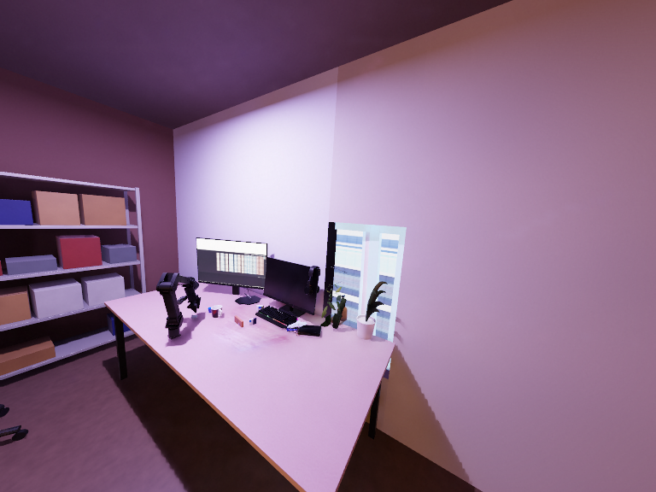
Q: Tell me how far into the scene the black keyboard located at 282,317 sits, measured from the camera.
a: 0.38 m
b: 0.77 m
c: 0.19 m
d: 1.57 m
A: d
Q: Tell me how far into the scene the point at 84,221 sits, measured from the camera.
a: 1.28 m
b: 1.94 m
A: b
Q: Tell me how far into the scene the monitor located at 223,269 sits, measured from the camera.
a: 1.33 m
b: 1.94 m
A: b
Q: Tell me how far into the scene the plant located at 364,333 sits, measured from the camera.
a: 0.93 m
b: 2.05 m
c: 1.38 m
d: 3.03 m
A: c
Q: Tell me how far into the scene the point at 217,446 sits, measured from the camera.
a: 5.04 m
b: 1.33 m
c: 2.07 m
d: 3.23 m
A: b
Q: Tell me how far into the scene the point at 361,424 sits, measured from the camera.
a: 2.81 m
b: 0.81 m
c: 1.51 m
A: b
